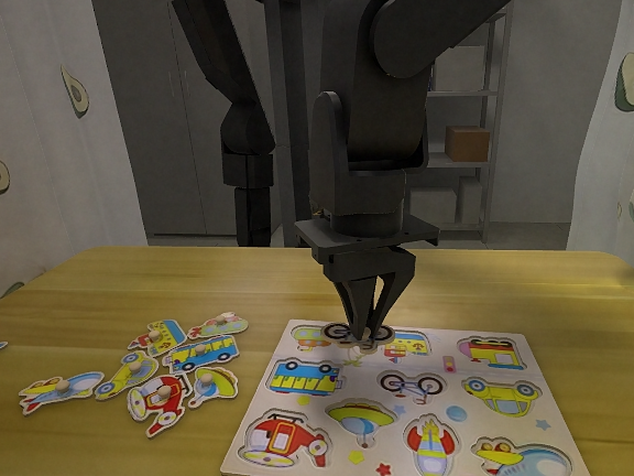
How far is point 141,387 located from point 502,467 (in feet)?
1.123

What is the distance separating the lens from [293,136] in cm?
83.6

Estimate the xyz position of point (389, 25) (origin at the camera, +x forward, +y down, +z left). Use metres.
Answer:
(0.222, -0.120, -0.041)

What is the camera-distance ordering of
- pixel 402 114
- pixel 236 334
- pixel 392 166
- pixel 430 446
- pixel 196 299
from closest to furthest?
pixel 402 114 < pixel 392 166 < pixel 430 446 < pixel 236 334 < pixel 196 299

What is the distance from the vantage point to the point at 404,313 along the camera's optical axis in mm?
511

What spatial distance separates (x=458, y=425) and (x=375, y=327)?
112 mm

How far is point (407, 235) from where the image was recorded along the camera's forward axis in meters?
0.292

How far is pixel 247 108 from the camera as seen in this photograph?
3.013 ft

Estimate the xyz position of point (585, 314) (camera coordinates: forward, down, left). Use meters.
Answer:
(0.478, 0.099, -0.345)

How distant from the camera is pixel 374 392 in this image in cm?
37.8

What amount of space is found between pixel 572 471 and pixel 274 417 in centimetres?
24.7

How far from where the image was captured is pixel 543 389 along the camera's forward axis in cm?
36.1

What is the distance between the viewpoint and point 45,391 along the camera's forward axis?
1.389ft

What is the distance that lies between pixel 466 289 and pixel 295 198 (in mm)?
442

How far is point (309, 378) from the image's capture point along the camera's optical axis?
1.341 ft

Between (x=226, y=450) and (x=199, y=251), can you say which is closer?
(x=226, y=450)

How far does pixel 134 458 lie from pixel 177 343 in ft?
0.499

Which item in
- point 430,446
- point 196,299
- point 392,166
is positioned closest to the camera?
point 392,166

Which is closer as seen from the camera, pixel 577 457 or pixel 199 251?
pixel 577 457

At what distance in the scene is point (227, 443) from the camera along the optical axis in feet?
1.139

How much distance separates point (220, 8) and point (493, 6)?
70.5 centimetres

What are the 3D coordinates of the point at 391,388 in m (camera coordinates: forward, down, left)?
(0.385, 0.148, -0.074)

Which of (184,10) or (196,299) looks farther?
(184,10)
